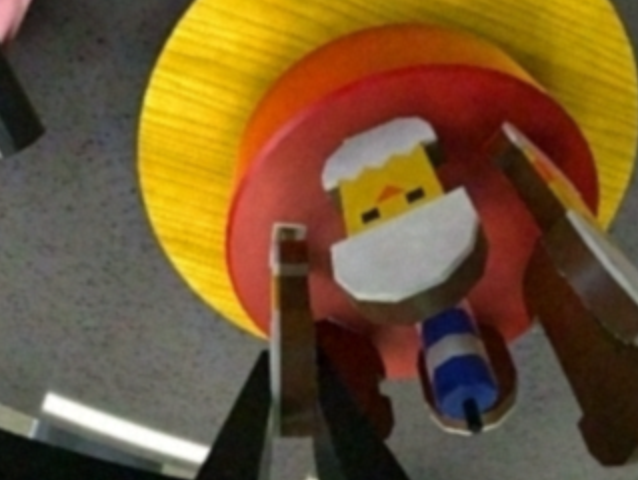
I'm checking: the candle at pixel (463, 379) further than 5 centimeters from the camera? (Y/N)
Y.

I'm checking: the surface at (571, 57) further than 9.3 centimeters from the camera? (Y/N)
Y.

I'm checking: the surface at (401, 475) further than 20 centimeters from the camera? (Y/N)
N.

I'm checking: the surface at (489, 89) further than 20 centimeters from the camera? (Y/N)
N.

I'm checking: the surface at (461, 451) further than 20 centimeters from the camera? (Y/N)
Y.

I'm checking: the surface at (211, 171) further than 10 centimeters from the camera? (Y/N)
Y.

